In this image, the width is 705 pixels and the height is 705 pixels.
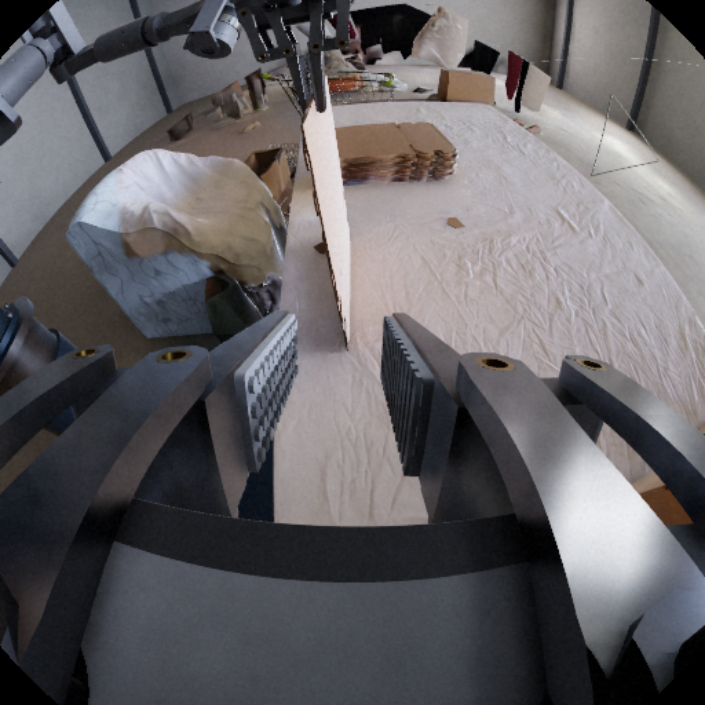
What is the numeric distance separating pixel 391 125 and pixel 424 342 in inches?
33.53

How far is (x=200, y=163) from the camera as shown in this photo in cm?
111.7

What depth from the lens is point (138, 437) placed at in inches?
0.90

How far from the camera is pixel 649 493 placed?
172 millimetres

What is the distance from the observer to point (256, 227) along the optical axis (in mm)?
1034

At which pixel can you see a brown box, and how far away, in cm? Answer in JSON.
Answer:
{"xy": [468, 92], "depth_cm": 100.2}

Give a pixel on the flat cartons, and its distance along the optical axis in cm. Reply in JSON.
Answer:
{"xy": [360, 143], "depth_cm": 61.4}

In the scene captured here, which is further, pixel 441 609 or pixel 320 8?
pixel 320 8

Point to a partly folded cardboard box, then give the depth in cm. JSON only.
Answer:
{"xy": [340, 302], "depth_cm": 34.1}

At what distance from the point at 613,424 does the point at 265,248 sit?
1154 mm

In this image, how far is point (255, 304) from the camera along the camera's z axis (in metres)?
1.200

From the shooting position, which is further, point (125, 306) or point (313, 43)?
point (125, 306)

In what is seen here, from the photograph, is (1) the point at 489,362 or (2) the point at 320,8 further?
(2) the point at 320,8

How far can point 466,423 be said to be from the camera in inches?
1.58

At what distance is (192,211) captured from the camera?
3.645 ft

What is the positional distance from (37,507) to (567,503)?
3.6cm

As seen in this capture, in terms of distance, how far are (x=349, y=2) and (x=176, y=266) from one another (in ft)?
3.555

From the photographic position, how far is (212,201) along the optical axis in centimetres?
113.8

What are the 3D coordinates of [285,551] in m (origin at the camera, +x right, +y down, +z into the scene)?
(-0.005, 0.014, 0.018)

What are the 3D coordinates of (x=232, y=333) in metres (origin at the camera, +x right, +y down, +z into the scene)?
(-0.405, -0.063, 1.011)
